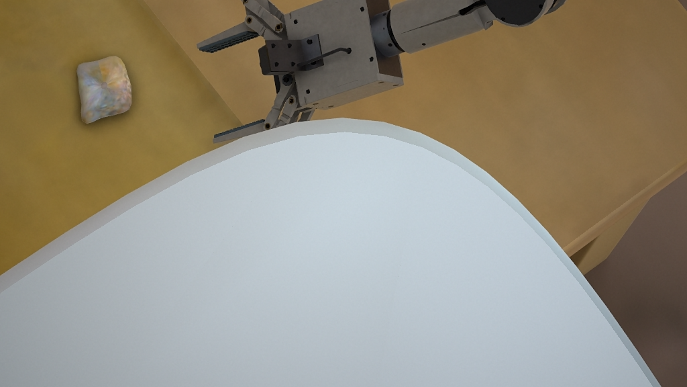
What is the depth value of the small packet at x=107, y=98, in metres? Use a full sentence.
The camera is separated from the small packet at x=107, y=98 by 1.79 metres.
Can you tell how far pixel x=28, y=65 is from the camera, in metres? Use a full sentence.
The estimated depth of pixel x=28, y=65 from the camera is 1.81 metres.
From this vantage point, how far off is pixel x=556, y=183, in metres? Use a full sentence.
Relative to the camera, pixel x=556, y=183 sits at a depth of 1.85 metres.
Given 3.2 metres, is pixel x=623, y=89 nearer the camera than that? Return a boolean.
True
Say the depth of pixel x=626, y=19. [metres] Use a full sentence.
Relative to the camera, pixel x=626, y=19 sits at a depth of 1.90 metres.
